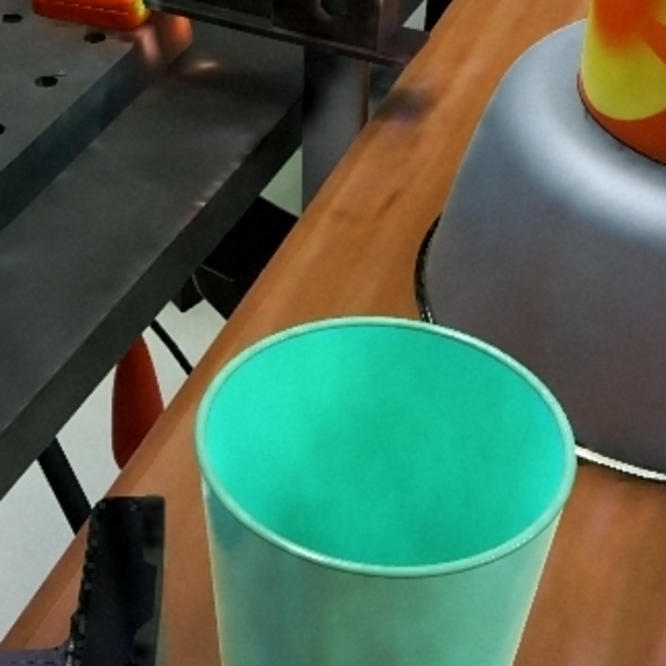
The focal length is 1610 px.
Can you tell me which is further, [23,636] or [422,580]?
[23,636]

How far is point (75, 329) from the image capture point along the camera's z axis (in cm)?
34.3

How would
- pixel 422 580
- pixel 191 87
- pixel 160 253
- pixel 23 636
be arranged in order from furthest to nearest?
pixel 191 87 > pixel 160 253 > pixel 23 636 > pixel 422 580

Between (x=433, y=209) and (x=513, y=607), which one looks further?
(x=433, y=209)

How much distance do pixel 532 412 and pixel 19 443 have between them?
13.7 centimetres

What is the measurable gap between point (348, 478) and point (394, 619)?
4.9cm

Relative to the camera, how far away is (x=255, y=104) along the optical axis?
419 millimetres

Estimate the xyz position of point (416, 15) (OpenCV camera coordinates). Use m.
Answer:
(0.107, -0.407, 2.069)

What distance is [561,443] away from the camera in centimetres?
21.4

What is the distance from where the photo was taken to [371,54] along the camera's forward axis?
1.299ft

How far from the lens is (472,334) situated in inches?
12.71

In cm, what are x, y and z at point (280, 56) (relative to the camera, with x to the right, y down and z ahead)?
(-1.4, -7.6, 43.9)

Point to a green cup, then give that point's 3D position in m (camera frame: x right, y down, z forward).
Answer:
[352, 629], at (0.002, 0.036, 0.201)

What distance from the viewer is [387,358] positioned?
23.3 cm

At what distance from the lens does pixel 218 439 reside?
8.68 inches

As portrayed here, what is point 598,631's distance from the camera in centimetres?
27.7

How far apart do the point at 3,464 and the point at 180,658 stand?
73mm

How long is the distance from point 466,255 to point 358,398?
3.66 inches
